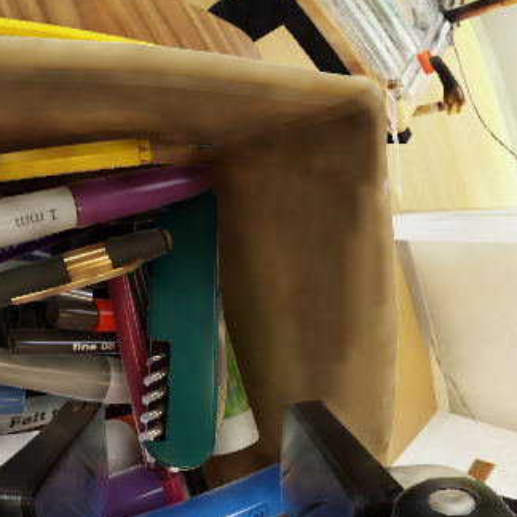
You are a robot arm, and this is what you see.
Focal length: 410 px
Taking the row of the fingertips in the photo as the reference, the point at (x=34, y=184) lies above it.
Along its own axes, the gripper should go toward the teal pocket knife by 1mm right and 14mm up.
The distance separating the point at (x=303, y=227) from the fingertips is 63mm.
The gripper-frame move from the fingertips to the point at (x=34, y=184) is 60mm left, 64mm up and 68mm forward.
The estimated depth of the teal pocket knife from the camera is 114mm.
